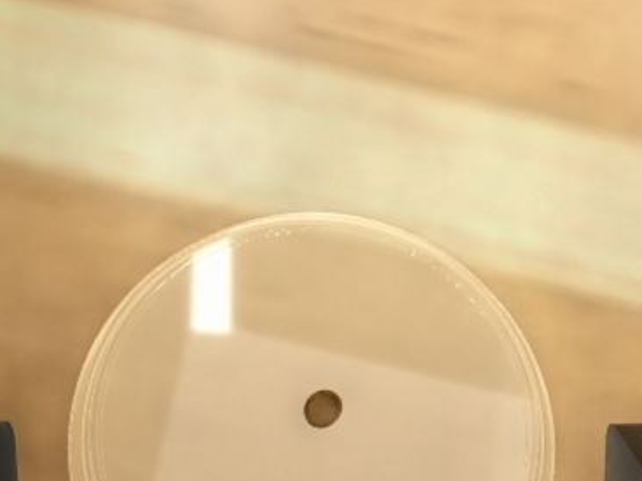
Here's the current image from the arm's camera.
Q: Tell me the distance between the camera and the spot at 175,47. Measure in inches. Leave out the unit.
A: 6.3
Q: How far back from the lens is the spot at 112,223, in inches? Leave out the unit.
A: 6.5
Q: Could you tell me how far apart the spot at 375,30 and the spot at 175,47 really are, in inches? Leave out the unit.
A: 1.3
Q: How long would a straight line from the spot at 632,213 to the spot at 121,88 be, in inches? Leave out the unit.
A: 3.4
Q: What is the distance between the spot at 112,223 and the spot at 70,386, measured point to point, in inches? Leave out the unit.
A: 1.1
